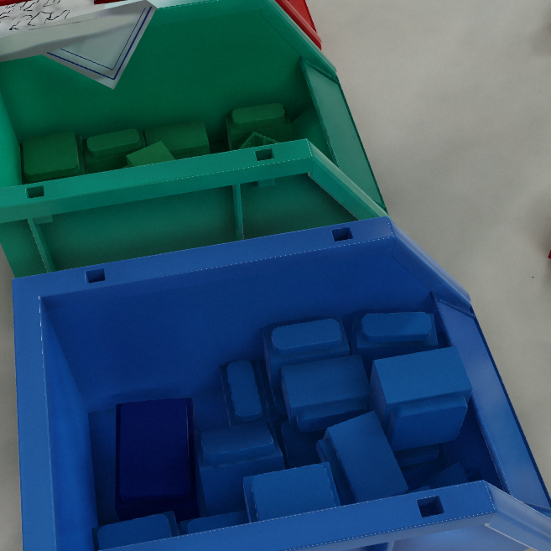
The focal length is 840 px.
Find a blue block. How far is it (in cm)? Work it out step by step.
Location: (309, 344)
Edge pixels: (265, 360), (347, 340)
Span in pixels = √((347 - 265)² + (360 - 340)²) = 84 px
True span ≈ 3.3 cm
Distance = focal length · true span / span in pixels = 840 · 3.3 / 84 = 33.0 cm
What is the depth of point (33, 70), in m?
0.391
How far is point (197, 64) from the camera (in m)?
0.403
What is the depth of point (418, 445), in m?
0.312
